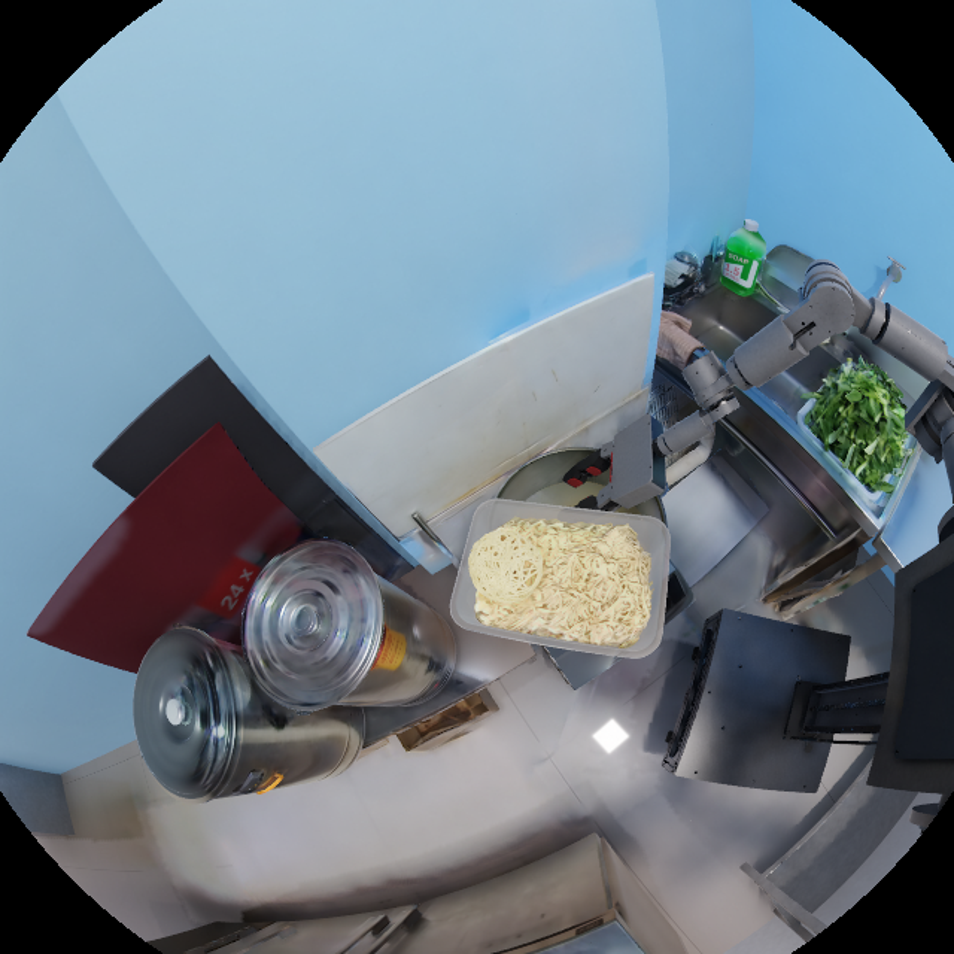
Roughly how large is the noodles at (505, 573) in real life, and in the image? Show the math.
Real size ~ 13.5 cm
Edge pixels: (505, 530), (505, 603)
Size in the image = 603 - 530 = 73 px
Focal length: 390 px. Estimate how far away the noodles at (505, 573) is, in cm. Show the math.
Depth = focal length * real size / size in the image = 390 * 13.5 / 73 = 72.1 cm
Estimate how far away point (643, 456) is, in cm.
71.9
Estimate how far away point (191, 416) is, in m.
0.54
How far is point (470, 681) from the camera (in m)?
1.06
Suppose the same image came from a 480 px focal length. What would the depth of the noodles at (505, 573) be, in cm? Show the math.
Depth = focal length * real size / size in the image = 480 * 13.5 / 73 = 88.8 cm
